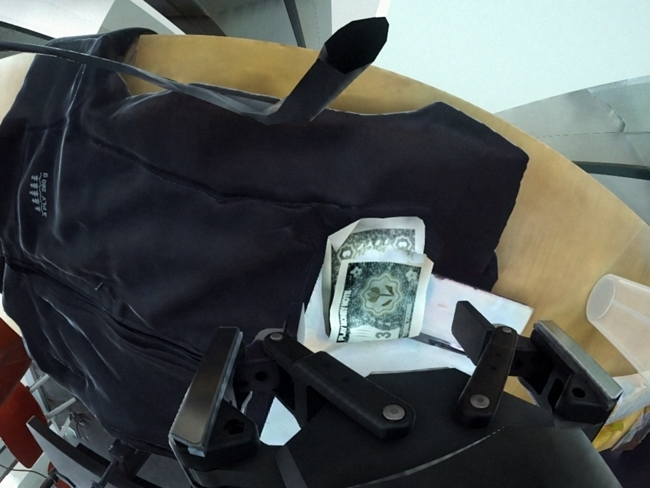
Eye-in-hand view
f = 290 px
What's the 3D distance the dollar bill at x=389, y=284 to pixel x=347, y=245? Answer: 4.0 cm
Estimate how far from the lens the dollar bill at x=389, y=284 is. Answer: 19.2 cm
How far does the camera sit from pixel x=468, y=207? Answer: 16.9 cm
what is distance of pixel x=265, y=180 to the camera Answer: 17.3 cm
